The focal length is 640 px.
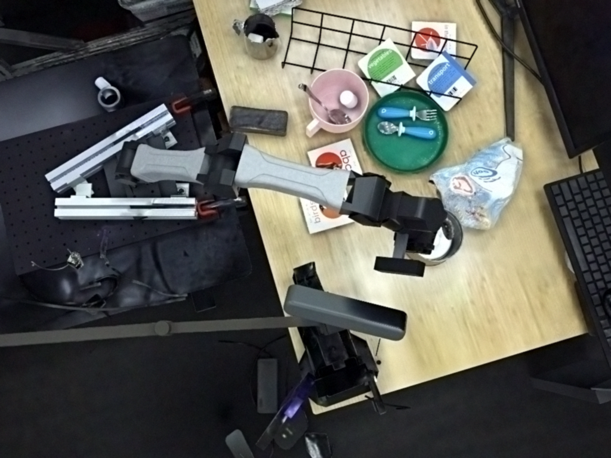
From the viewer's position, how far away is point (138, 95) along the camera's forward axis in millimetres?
1470

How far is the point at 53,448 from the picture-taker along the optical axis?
202.4 centimetres

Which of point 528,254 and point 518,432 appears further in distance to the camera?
point 518,432

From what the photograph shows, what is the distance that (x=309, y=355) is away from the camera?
50.72 inches

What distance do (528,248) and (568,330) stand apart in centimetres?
19.0

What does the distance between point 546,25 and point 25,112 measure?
3.801 ft

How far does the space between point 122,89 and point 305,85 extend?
451mm

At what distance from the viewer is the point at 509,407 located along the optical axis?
80.72 inches

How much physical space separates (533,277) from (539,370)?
83.7 centimetres

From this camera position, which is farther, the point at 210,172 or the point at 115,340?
the point at 115,340

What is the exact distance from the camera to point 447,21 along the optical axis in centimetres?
145.3

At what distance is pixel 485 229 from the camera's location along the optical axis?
132.5 cm

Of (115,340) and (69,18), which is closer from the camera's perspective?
(115,340)

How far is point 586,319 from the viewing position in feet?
4.384

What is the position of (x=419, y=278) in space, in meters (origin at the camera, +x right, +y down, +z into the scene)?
(0.244, 0.105, 1.361)

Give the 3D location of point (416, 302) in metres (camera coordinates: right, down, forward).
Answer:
(0.236, 0.156, 1.353)

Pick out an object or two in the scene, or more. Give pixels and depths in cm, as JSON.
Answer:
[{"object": "silver metal pitcher", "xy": [264, 51], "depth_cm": 139.1}, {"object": "black wire rack", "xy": [312, 11], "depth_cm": 133.8}, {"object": "dark rounded rectangular block", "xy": [240, 117], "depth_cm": 138.5}]

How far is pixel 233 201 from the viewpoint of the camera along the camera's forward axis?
4.563 feet
